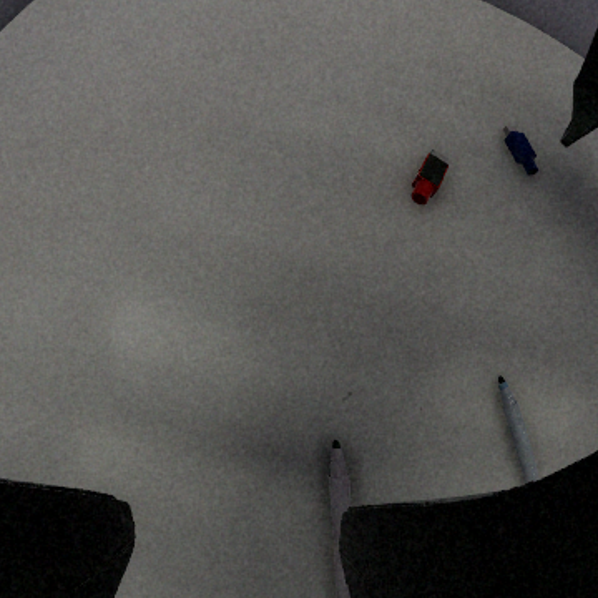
Measure the straight-line distance from the blue pen cap seen at (512, 135) to the white pen seen at (517, 417). A rough figure will do.
around 19 cm
Measure the straight-line distance from the red pen cap seen at (422, 181) to the spot at (386, 112). A rough figure will do.
around 7 cm
Measure the straight-line distance from the spot at (328, 24) to the spot at (482, 341). A rough figure will do.
around 27 cm
Measure the straight-line distance from the spot at (65, 198) to the spot at (431, 336). A rough figure will do.
around 22 cm
Measure the straight-line distance from the spot at (156, 527) to the spot at (245, 186). A rough figure will do.
around 18 cm
Compute the depth of the red pen cap seen at (422, 181) in camera coordinates. A rough figure will do.
around 18 cm
nearer the camera? the blue pen cap seen at (512, 135) or the spot at (482, 341)
the spot at (482, 341)
Would you say the white pen seen at (517, 417) lies more than 8.5 cm from where the camera is? Reply YES or NO.
YES
